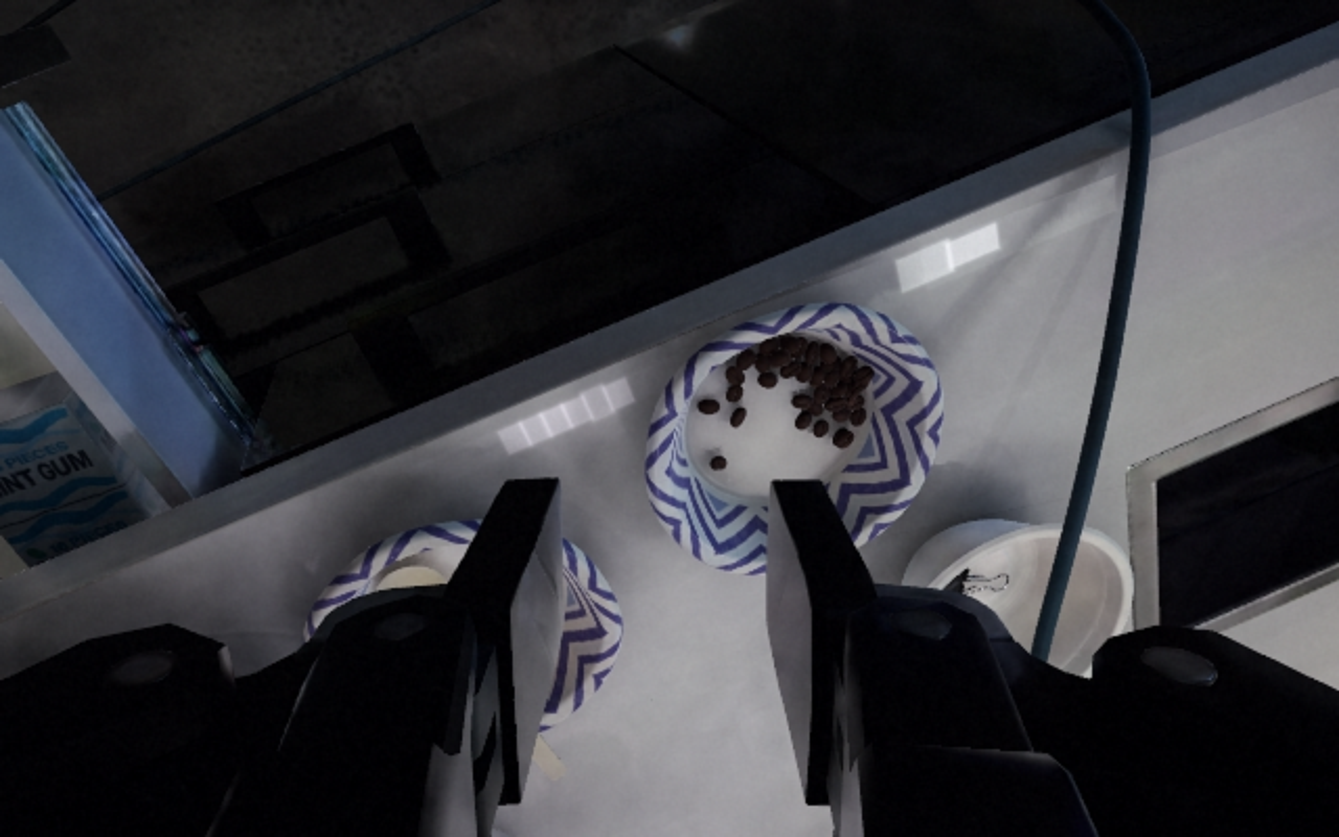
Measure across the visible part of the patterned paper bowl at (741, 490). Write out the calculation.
Real span ~ 14.9 cm
Edges: (646, 479), (943, 391)
Apparent span = sqrt((943 - 646)**2 + (479 - 391)**2) = 310 px
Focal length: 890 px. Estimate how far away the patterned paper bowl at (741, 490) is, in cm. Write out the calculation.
Distance from the camera = focal length * real span / apparent span = 890 * 14.9 / 310 = 42.8 cm
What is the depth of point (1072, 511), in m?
0.42
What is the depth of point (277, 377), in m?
0.55
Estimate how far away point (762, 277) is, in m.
0.44
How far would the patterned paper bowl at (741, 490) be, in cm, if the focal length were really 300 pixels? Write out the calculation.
Distance from the camera = focal length * real span / apparent span = 300 * 14.9 / 310 = 14.4 cm
